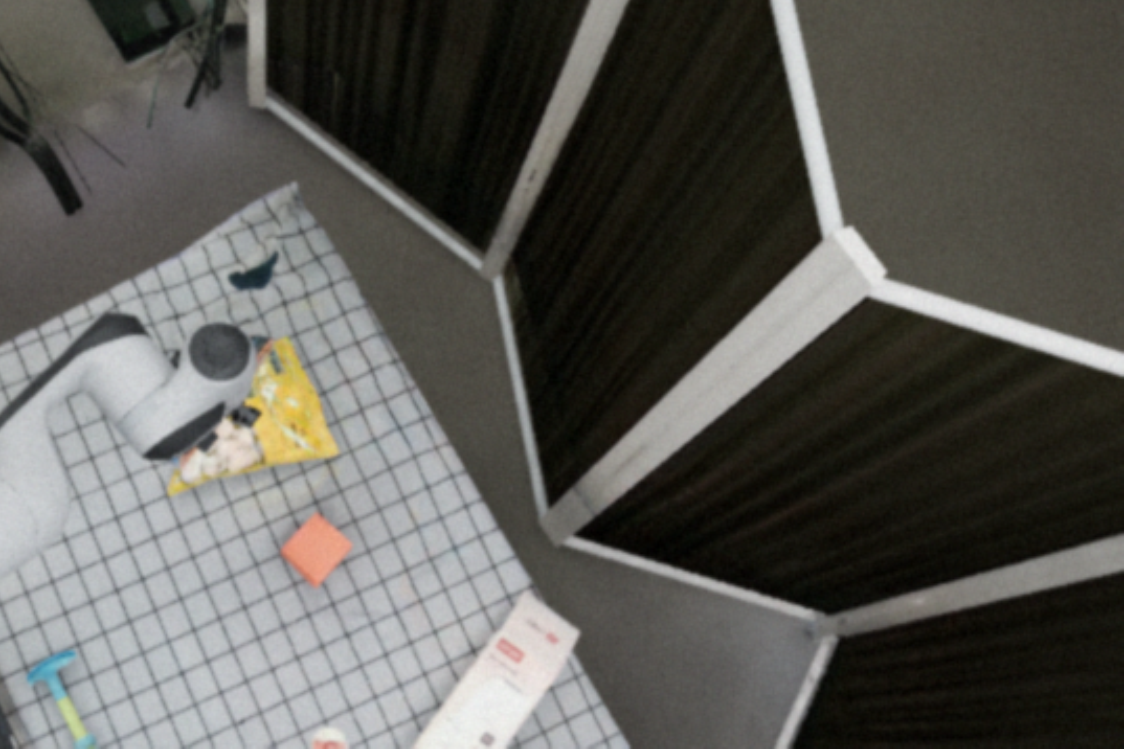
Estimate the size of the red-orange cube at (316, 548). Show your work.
Physical size ≈ 7.6 cm
Edge pixels: (297, 570), (334, 529)
Apparent size = √((334 − 297)² + (570 − 529)²) = 55 px
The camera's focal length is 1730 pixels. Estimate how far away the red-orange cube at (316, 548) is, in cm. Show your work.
Distance from the camera = focal length × physical size ÷ apparent size = 1730 × 7.6 ÷ 55 = 239.1 cm
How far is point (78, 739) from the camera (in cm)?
232.1
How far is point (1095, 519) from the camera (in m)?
1.939
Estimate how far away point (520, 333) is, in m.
3.061
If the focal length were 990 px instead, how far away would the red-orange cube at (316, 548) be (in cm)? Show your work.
Distance from the camera = focal length × physical size ÷ apparent size = 990 × 7.6 ÷ 55 = 136.8 cm
